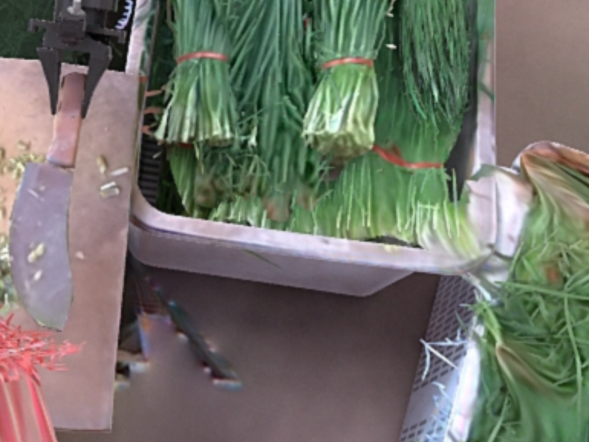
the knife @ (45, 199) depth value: 1.01m
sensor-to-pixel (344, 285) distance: 1.43m
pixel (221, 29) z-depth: 1.20m
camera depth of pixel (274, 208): 1.21m
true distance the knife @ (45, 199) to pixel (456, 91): 0.52m
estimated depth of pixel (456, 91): 1.20m
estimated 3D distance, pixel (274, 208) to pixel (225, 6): 0.26m
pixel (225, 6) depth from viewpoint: 1.21m
